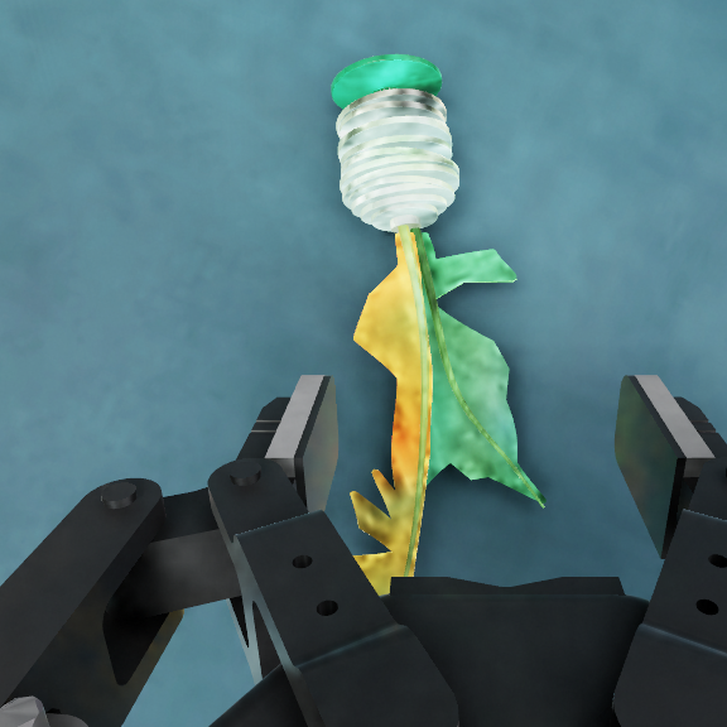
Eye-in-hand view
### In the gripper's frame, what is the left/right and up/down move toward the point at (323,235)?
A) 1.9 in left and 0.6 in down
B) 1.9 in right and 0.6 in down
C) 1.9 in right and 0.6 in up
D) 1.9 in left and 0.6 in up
D)

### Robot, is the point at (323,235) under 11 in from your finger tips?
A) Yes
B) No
A)

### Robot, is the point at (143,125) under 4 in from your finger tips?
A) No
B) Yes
A)

